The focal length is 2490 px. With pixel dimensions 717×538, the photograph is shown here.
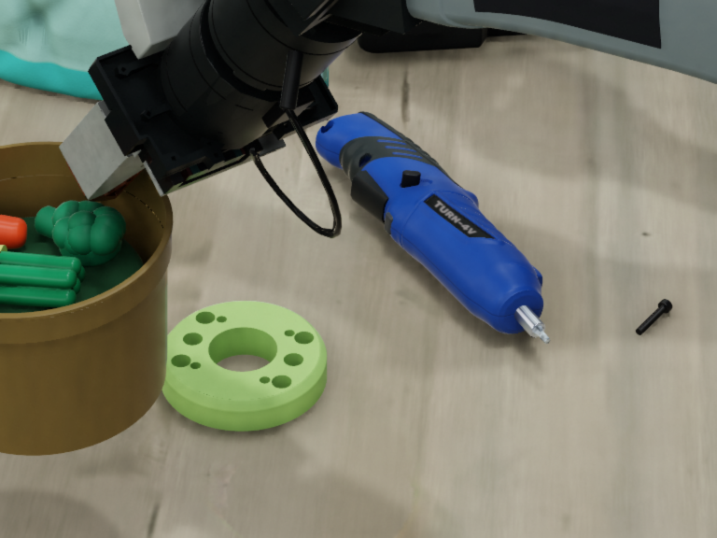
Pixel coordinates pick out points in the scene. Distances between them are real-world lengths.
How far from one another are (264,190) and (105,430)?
34.9 cm

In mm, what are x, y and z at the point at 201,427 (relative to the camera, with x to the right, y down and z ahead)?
(-84, 84, 1323)

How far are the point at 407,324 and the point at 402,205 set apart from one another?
0.07 meters

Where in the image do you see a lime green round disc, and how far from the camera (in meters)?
[187,372], 1.328 meters

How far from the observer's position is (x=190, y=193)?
4.881 ft

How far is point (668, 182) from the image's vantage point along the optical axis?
150.1cm

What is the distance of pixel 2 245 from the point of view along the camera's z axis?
117.2 cm

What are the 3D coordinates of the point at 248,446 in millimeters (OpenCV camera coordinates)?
(-58, 94, 1311)

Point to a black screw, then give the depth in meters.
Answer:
(663,305), 1.397 meters

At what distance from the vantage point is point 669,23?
2.900 feet

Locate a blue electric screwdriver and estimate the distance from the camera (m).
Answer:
(394,182), 1.435 m

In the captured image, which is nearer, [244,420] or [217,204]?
[244,420]

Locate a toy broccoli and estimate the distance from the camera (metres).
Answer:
(77, 234), 1.172 metres

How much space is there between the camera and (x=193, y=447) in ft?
4.30

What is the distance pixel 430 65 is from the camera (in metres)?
1.60

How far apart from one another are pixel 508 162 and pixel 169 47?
459 mm

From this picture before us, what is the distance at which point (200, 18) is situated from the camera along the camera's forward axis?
106.1cm

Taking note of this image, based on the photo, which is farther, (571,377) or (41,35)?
(41,35)

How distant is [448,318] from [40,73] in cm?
33.3

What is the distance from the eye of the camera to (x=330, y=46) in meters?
1.02

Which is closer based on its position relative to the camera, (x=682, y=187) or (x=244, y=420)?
(x=244, y=420)
